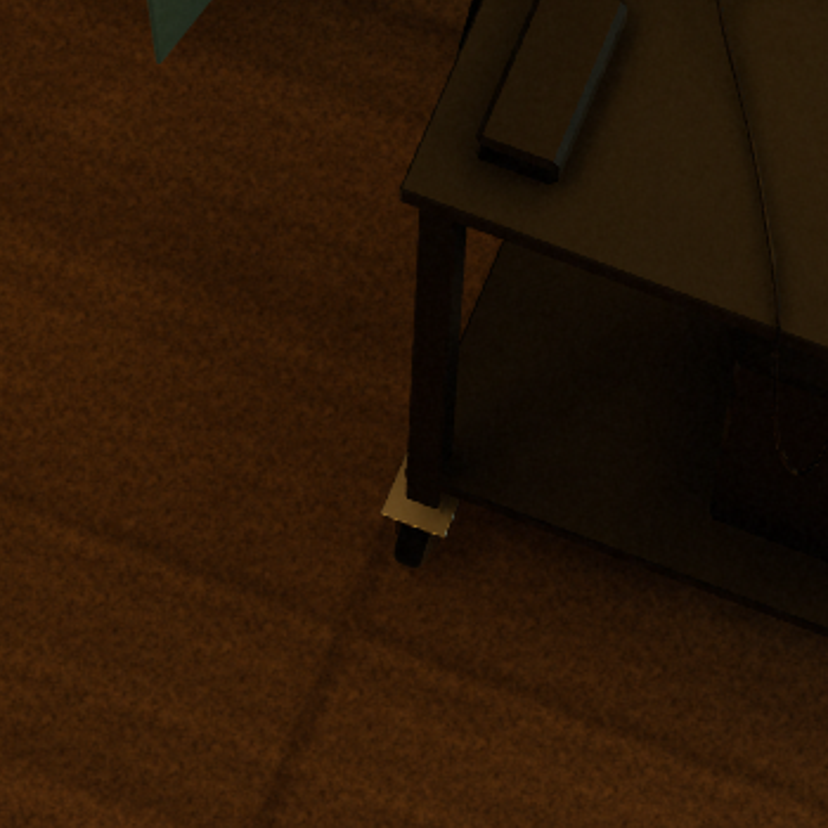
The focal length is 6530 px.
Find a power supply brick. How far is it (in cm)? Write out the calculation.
Location: (587, 29)
Endpoints: (508, 60), (593, 96)
Size in pixels = √((593 − 508)² + (96 − 60)²) = 92 px
True size ≈ 6.3 cm
Distance = focal length × true size ÷ size in pixels = 6530 × 6.3 ÷ 92 = 447.2 cm
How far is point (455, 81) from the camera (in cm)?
452.0
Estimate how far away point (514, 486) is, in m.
5.016
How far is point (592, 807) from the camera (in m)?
5.078
